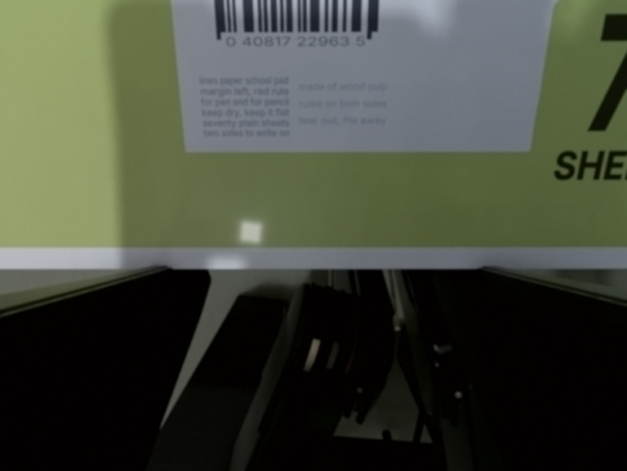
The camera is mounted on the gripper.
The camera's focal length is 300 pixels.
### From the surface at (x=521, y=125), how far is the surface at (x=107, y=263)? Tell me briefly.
0.100 m or so.

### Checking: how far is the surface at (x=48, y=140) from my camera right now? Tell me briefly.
Estimated at 0.066 m.

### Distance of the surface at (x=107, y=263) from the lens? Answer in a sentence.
That's 0.073 m.

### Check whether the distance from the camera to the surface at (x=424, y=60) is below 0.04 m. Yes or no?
No

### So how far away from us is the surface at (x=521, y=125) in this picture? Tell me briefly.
Around 0.065 m.

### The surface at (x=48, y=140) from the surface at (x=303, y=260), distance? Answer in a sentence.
I get 0.063 m.

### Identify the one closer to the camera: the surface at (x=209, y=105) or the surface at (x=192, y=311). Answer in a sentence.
The surface at (x=209, y=105) is closer.

